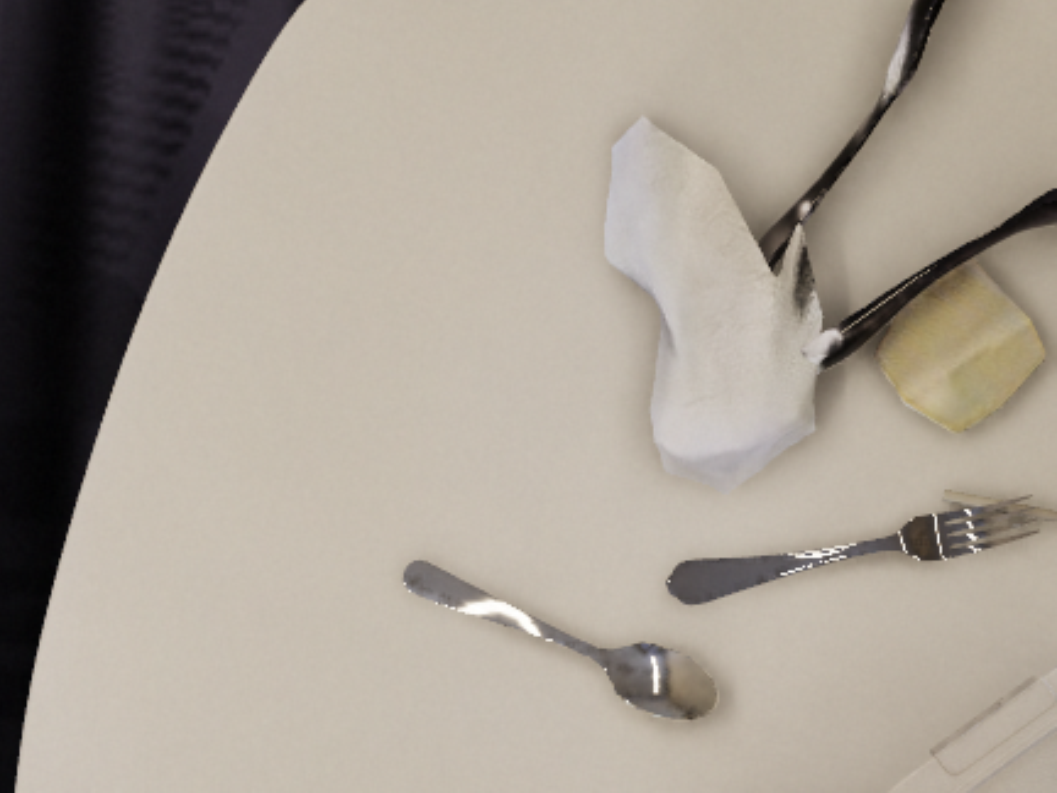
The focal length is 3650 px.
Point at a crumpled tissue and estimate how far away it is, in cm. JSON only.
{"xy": [752, 412], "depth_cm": 178.0}
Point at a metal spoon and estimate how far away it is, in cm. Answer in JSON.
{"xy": [671, 686], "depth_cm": 179.0}
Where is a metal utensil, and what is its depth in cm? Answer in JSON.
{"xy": [935, 547], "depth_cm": 178.4}
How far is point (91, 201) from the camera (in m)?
2.672
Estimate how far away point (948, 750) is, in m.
1.659
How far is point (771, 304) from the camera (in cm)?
177.6
